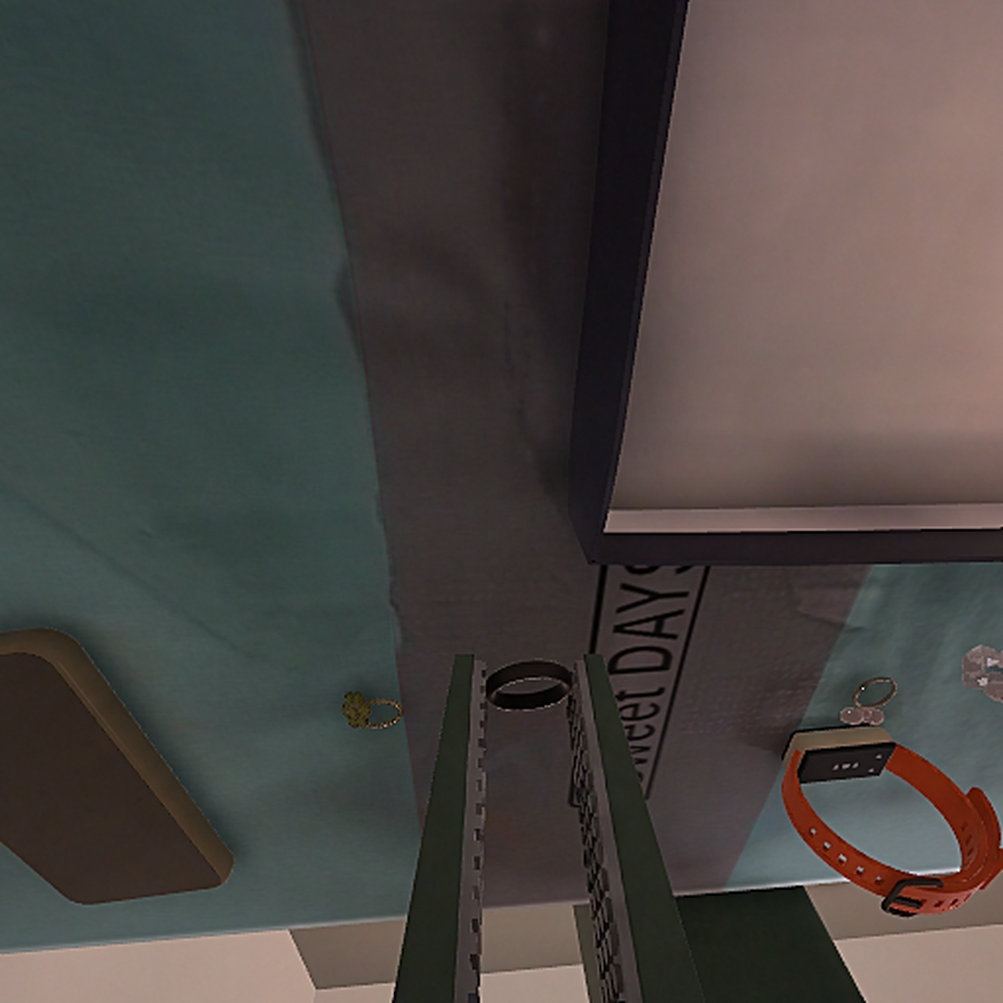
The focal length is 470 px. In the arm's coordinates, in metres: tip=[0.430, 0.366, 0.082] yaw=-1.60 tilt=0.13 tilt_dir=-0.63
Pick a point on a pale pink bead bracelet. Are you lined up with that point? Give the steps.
Pale pink bead bracelet: at (978, 659)
Spot straight below the gripper: (511, 580)
Gap right in the picture: about 0.191 m
Gap up in the picture: about -0.045 m
Picture right, in the arm's axes = (cos(yaw), sin(yaw)) = (cos(-1.60), sin(-1.60)) = (-0.029, -1.000)
Picture up, in the arm's axes = (-sin(yaw), cos(yaw)) = (1.000, -0.029)
Move = gap right * picture right + gap up * picture up = 0.191 * (-0.029, -1.000) + (-0.045) * (1.000, -0.029) = (-0.051, -0.190) m
Target = tip + move = (0.430, 0.366) + (-0.051, -0.190) = (0.379, 0.176) m
Distance to move = sqrt((-0.051)^2 + (-0.190)^2) = 0.197 m
Lined up (within 0.02 m)? 0.197 >= 0.02, so no
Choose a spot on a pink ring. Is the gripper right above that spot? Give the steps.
Pink ring: at (864, 712)
Spot straight below the gripper: (511, 580)
Gap right in the picture: about 0.155 m
Gap up in the picture: about -0.076 m
Picture right, in the arm's axes = (cos(yaw), sin(yaw)) = (cos(-1.60), sin(-1.60)) = (-0.029, -1.000)
Picture up, in the arm's axes = (-sin(yaw), cos(yaw)) = (1.000, -0.029)
Move = gap right * picture right + gap up * picture up = 0.155 * (-0.029, -1.000) + (-0.076) * (1.000, -0.029) = (-0.080, -0.153) m
Target = tip + move = (0.430, 0.366) + (-0.080, -0.153) = (0.350, 0.213) m
Distance to move = sqrt((-0.080)^2 + (-0.153)^2) = 0.173 m
Lined up (within 0.02 m)? 0.173 >= 0.02, so no
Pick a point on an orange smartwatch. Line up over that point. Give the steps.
Orange smartwatch: at (982, 821)
Spot straight below the gripper: (511, 580)
Gap right in the picture: about 0.181 m
Gap up in the picture: about -0.094 m
Picture right, in the arm's axes = (cos(yaw), sin(yaw)) = (cos(-1.60), sin(-1.60)) = (-0.029, -1.000)
Picture up, in the arm's axes = (-sin(yaw), cos(yaw)) = (1.000, -0.029)
Move = gap right * picture right + gap up * picture up = 0.181 * (-0.029, -1.000) + (-0.094) * (1.000, -0.029) = (-0.099, -0.178) m
Target = tip + move = (0.430, 0.366) + (-0.099, -0.178) = (0.331, 0.188) m
Distance to move = sqrt((-0.099)^2 + (-0.178)^2) = 0.204 m
Lined up to begin with (within 0.02 m)? 0.204 >= 0.02, so no
